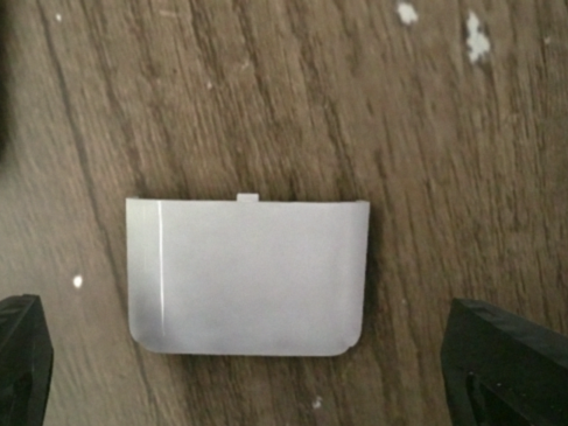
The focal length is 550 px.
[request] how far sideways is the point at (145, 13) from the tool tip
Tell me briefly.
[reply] 2.2 centimetres left to line up with the point at (145, 13).
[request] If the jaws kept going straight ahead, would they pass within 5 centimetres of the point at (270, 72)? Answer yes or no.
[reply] Yes.
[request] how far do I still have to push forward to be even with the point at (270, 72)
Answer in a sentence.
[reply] That'd be 5.2 centimetres.
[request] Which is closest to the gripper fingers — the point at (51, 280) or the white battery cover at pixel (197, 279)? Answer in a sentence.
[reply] The white battery cover at pixel (197, 279) sits closer.
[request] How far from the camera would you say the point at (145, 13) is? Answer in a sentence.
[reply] The depth is 12.1 centimetres.
